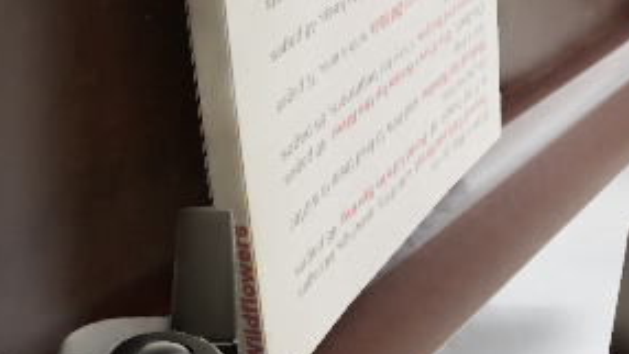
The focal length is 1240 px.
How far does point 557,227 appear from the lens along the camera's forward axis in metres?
0.357

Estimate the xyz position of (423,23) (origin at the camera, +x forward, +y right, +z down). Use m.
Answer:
(0.267, 0.023, -0.033)

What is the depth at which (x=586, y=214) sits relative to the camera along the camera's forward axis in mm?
669

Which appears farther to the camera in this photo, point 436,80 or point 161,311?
point 436,80

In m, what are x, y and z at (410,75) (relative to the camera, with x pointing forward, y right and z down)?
(0.264, 0.020, -0.021)

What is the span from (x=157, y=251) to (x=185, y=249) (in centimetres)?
8.0

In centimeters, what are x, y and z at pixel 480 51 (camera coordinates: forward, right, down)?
(29.9, 4.0, -3.0)

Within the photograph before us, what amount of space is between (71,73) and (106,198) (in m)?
0.026

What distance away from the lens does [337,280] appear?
243 millimetres

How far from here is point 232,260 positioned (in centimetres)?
14.6

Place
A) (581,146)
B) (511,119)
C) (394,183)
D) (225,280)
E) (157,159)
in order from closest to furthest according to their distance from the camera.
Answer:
1. (225,280)
2. (157,159)
3. (394,183)
4. (511,119)
5. (581,146)

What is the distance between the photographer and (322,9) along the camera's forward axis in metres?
0.224

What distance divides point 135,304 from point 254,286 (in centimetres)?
2.5

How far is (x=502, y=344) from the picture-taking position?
1.750 feet

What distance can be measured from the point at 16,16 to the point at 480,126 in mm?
153

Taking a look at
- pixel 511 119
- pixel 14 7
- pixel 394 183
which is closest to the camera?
pixel 14 7

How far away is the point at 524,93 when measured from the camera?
0.389 metres

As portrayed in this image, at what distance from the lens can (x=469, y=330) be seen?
54.3cm

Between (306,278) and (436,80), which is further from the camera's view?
(436,80)

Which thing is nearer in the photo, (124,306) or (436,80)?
(124,306)

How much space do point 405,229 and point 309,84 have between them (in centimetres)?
6.1

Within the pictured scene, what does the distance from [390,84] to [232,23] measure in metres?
0.068

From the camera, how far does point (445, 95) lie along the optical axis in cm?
28.4
